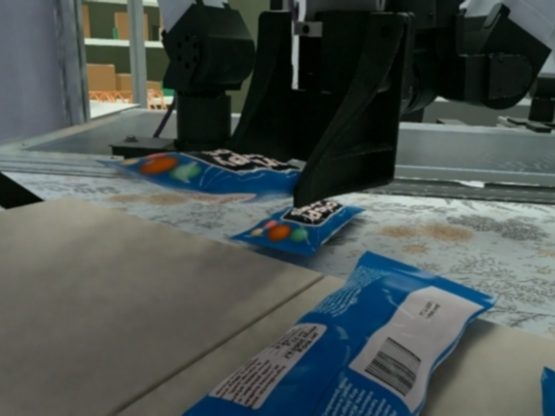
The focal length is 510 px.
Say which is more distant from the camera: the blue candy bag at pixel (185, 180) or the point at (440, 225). Looks like the point at (440, 225).
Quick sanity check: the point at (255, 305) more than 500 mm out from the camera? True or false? false
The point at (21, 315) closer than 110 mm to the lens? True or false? false
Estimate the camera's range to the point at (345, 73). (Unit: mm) Depth: 325 mm.
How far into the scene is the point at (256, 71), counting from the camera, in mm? Estimated at 337 mm.
